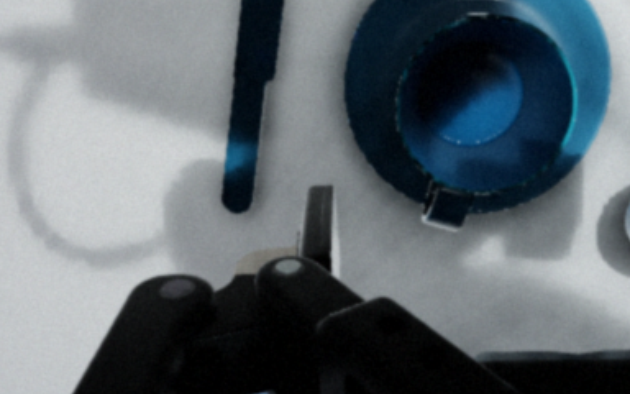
| d(the blue mug @ 509,74, the toy knife @ 256,41) | 10 cm |
| 3D dist the spot at pixel 422,345 to the spot at pixel 35,266 | 25 cm |
| front-most of the spot at pixel 263,389, the toy knife @ 256,41 | The spot at pixel 263,389 |
| distance between the spot at pixel 476,25 and the spot at pixel 15,48 | 18 cm |
| distance from camera to the blue mug @ 509,74 | 25 cm |
| the spot at pixel 15,48 camera depth | 27 cm |
| nearer item, the spot at pixel 476,25 vs the spot at pixel 258,202 | The spot at pixel 476,25 |
